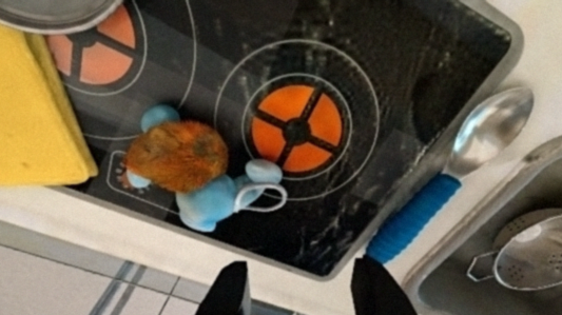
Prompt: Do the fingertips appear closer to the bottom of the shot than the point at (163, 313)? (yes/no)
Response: No.

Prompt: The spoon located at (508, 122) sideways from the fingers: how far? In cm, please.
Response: 12 cm to the right, approximately.

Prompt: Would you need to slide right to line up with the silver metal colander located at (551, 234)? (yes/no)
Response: yes

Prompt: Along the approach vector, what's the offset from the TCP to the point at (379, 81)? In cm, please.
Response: Around 5 cm forward.

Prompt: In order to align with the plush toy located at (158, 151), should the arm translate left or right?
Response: The answer is left.

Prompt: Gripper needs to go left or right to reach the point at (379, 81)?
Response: For the point at (379, 81), it's right.

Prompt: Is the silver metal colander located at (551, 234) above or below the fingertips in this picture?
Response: In the picture, the silver metal colander located at (551, 234) is above the fingertips.

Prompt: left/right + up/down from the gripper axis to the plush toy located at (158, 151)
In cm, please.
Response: The gripper should go 7 cm to the left and 6 cm up.

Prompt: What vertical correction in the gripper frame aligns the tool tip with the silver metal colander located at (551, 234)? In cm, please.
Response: The up/down move of the end effector in its own frame that lines it up with the silver metal colander located at (551, 234) is 8 cm down.

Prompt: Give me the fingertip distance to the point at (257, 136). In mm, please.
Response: I estimate 76 mm.

